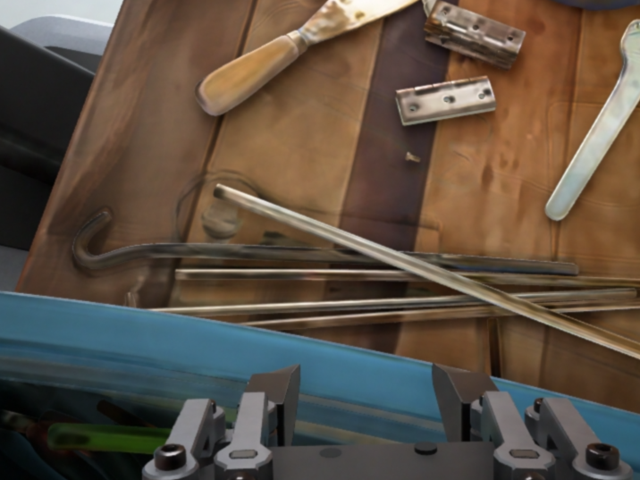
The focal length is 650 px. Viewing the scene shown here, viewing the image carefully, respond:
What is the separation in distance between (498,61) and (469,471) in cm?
36.7

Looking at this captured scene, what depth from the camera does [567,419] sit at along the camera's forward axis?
0.446 feet

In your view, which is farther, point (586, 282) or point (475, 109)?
point (475, 109)

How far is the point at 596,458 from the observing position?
0.370 feet

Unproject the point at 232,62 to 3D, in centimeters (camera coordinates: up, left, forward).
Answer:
(11.6, 5.7, 42.8)

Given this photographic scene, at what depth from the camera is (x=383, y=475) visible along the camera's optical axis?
126 millimetres

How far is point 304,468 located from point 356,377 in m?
0.128

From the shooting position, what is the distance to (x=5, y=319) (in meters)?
0.261

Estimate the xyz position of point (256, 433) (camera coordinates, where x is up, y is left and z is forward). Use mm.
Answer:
(-39, 13, 131)

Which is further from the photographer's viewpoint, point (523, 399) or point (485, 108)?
point (485, 108)

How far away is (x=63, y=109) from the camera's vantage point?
0.802 m

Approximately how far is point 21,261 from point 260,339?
72.3 cm

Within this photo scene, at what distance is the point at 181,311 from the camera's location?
382mm

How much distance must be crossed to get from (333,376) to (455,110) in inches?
9.27

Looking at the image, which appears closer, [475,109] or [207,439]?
[207,439]

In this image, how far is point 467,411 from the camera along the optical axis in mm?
171

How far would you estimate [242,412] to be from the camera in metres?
0.144
